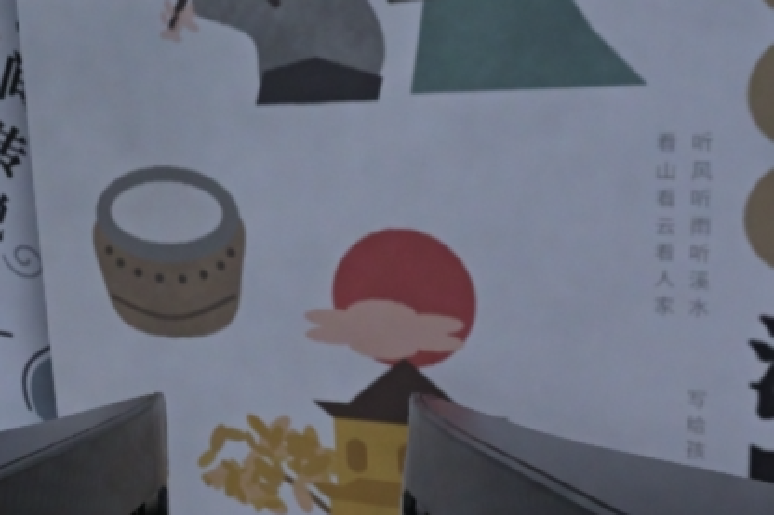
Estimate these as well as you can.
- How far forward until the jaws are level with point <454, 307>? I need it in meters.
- 0.044 m
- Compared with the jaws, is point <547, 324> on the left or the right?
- right
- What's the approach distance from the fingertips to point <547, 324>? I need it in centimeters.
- 3.8 cm
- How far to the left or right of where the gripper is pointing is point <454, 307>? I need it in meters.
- 0.030 m to the right
